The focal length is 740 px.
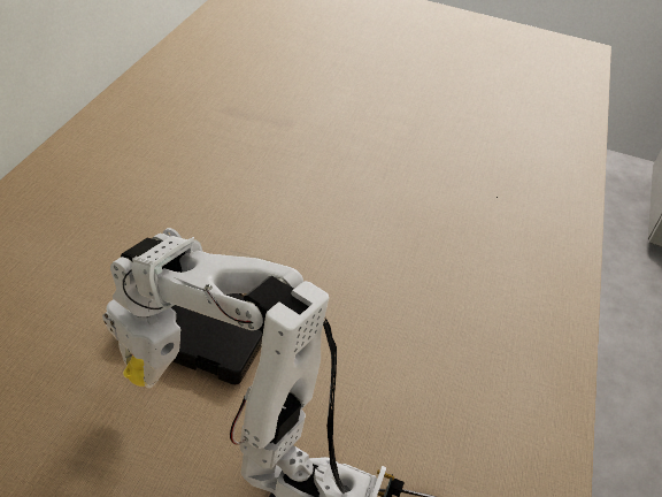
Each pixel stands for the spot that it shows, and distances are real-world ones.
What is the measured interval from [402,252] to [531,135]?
41.0 cm

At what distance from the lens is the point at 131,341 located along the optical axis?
65.7 cm

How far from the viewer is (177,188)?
3.370 ft

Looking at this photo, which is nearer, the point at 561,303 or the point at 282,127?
the point at 561,303

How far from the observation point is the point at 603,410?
1789 mm

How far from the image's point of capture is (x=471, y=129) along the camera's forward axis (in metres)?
1.243

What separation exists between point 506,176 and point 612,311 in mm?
1070

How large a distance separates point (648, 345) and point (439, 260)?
4.039 feet

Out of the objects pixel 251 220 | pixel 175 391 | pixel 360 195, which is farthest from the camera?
pixel 360 195

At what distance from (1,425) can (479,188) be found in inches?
28.52

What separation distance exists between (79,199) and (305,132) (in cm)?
36.7

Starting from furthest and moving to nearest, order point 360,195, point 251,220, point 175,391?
point 360,195
point 251,220
point 175,391

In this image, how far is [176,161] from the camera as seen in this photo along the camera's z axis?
42.21 inches

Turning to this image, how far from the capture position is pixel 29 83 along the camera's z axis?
3.266ft

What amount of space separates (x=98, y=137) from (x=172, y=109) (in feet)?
0.443

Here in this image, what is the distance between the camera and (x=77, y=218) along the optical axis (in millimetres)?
955

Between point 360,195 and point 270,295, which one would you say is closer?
point 270,295

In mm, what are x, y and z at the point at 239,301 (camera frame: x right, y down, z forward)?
(-66, 39, 538)

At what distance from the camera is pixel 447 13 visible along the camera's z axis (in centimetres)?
158.5

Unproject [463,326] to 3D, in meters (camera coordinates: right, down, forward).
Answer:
(0.160, 0.094, 0.900)

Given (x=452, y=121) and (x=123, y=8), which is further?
(x=452, y=121)

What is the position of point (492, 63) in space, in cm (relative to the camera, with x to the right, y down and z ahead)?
(31.0, -35.5, 143.4)

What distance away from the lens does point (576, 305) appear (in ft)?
3.129
